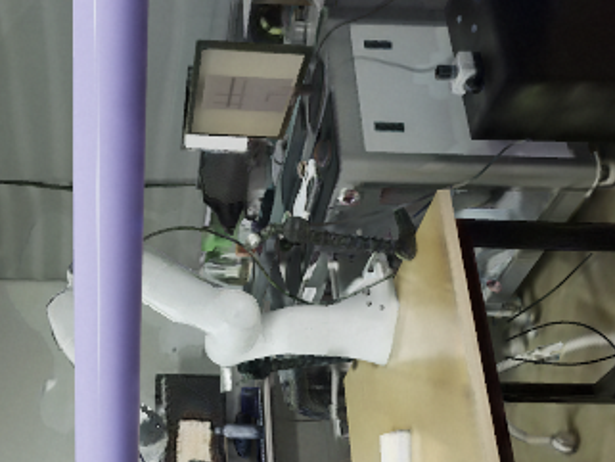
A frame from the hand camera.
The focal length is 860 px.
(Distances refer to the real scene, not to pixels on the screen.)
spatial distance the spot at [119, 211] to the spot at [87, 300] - 1 centimeter
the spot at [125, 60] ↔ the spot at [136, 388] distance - 3 centimeters
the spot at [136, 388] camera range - 9 centimeters
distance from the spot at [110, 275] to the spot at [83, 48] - 2 centimeters
